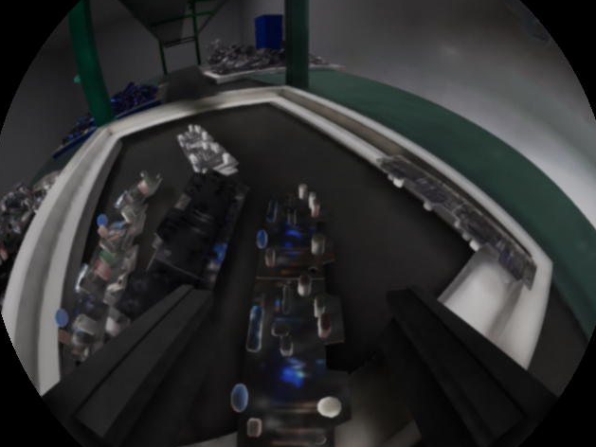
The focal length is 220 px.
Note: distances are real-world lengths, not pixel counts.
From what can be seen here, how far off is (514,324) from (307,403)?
10.4 centimetres

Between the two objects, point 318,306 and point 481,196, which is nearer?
point 318,306

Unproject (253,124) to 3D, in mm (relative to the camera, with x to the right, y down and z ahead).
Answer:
(-60, -133, 265)

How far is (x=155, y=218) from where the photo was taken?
0.477 feet

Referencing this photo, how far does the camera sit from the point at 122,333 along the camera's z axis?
0.034m

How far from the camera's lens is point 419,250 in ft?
0.407

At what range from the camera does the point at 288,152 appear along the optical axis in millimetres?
206

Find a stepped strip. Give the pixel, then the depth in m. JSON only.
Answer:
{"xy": [433, 187], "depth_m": 0.140}

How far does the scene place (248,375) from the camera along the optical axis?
6.5cm

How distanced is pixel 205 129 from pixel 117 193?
151mm

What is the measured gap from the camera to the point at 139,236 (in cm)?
13.3

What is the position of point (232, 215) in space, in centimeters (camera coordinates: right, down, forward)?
(-4.0, -0.5, 12.9)

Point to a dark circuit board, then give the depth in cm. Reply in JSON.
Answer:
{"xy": [302, 243], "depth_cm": 11.9}

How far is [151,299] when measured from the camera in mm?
76

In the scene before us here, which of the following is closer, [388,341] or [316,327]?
[388,341]

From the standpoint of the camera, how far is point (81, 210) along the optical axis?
119 mm

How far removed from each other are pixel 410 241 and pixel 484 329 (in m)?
0.075

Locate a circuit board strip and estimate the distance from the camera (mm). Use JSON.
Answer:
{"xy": [118, 223], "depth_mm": 116}

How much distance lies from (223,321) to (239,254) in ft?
0.137

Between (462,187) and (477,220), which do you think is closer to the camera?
(477,220)
